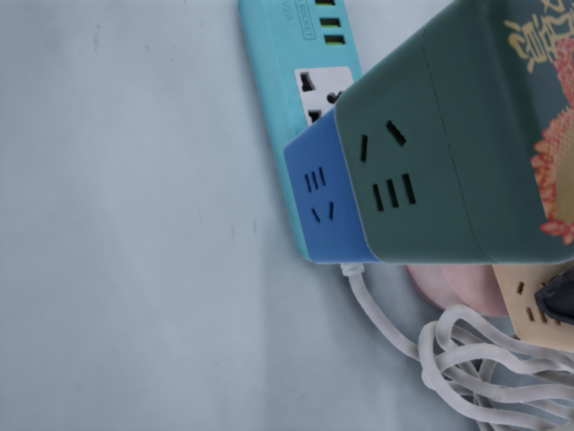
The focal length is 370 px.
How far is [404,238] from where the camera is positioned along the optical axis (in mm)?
97

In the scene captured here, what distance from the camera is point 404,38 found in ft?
0.845

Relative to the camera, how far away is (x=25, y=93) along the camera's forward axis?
0.166 m

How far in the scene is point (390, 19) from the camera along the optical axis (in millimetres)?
255

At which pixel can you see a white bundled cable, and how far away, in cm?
(456,354), 19.3 cm

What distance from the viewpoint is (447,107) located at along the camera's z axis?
76mm

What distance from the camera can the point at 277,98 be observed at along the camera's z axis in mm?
190

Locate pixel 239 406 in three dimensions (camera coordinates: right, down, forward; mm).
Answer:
(-24, 95, 185)

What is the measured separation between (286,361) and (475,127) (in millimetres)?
161

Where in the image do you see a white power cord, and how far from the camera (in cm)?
(375, 313), 20.0 cm

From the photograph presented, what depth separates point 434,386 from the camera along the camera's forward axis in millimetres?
196

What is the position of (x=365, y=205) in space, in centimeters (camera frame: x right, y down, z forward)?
(2.3, -0.3, 10.9)

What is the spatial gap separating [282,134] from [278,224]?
0.161ft

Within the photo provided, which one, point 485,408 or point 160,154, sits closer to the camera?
point 160,154

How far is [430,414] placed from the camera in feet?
0.746

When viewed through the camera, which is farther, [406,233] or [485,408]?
[485,408]

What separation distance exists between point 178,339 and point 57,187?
0.294 feet

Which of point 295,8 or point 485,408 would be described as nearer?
point 295,8

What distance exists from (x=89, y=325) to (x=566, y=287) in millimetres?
213
